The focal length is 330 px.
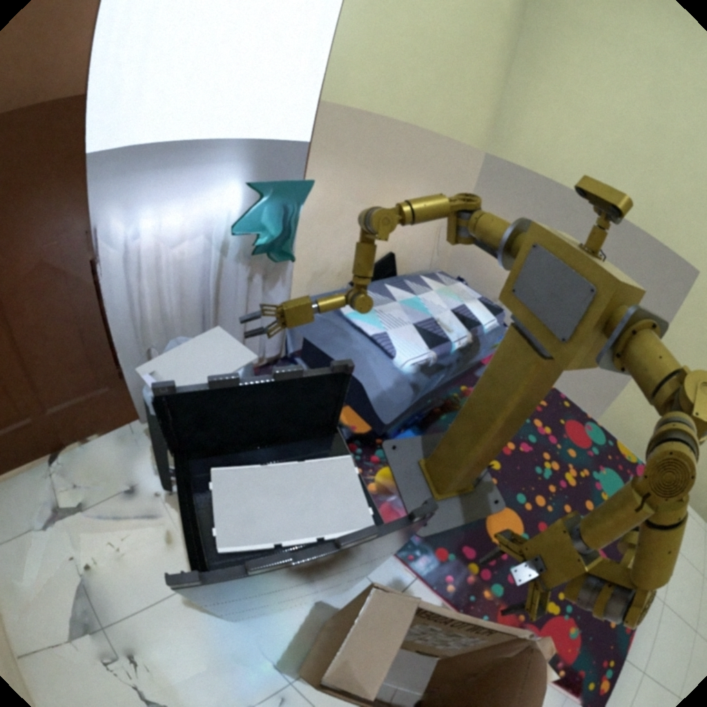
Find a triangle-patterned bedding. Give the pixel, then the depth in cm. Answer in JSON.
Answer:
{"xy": [415, 326], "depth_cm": 137.2}

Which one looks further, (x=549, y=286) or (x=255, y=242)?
(x=255, y=242)

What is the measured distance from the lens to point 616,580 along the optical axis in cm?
28.0

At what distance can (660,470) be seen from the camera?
209 mm

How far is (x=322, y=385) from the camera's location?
0.620 metres

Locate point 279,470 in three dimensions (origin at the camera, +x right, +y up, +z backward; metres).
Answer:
(-0.147, -0.231, -0.613)

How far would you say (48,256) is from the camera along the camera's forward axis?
1.993 ft

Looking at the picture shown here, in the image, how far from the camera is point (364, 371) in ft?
3.942

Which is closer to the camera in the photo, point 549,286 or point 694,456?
point 694,456

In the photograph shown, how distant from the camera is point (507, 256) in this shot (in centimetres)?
86.0

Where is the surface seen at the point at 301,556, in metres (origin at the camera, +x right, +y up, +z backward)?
(-0.063, -0.245, -0.342)

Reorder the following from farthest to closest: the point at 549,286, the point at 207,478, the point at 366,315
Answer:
the point at 366,315 → the point at 549,286 → the point at 207,478

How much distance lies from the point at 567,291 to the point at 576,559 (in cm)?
57.7

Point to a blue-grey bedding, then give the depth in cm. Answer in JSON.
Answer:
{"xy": [378, 373], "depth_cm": 112.8}

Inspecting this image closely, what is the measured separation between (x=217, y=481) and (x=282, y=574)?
274 millimetres

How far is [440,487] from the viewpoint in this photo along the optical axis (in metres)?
1.160

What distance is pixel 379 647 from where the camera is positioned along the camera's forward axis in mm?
381

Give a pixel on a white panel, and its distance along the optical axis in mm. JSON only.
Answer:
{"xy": [308, 487], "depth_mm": 600}

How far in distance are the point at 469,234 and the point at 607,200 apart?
52.2 centimetres

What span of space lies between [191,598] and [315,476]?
1.133 ft
